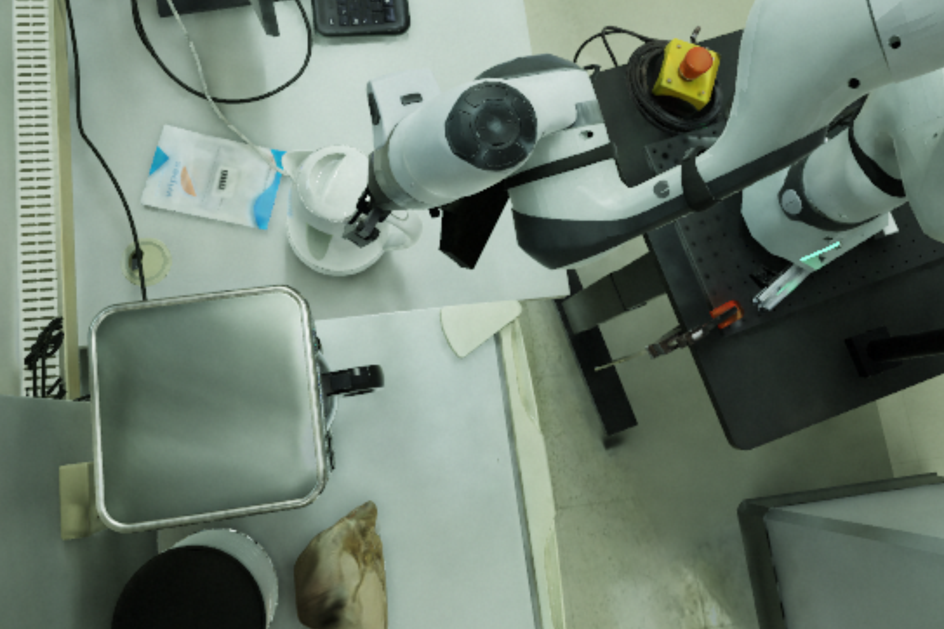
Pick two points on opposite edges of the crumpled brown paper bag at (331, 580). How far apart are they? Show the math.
Physical size ≈ 11.3 cm
Edge pixels: (293, 580), (385, 580)
Size in the image = 385 − 293 = 92 px
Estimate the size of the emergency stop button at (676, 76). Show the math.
Physical size ≈ 8.9 cm
Edge pixels: (655, 69), (712, 88)
Size in the image = √((712 − 655)² + (88 − 69)²) = 60 px
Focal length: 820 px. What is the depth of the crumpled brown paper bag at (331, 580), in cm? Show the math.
Depth = focal length × physical size / size in the image = 820 × 11.3 / 92 = 100.7 cm
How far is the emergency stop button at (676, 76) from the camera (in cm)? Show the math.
Depth = focal length × physical size / size in the image = 820 × 8.9 / 60 = 121.6 cm
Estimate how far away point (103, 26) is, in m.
1.32
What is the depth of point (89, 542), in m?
0.95
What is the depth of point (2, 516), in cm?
72.0
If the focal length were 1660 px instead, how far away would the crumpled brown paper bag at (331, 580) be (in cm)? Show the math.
Depth = focal length × physical size / size in the image = 1660 × 11.3 / 92 = 203.9 cm
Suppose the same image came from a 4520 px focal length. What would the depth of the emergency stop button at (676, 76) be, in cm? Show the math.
Depth = focal length × physical size / size in the image = 4520 × 8.9 / 60 = 670.5 cm
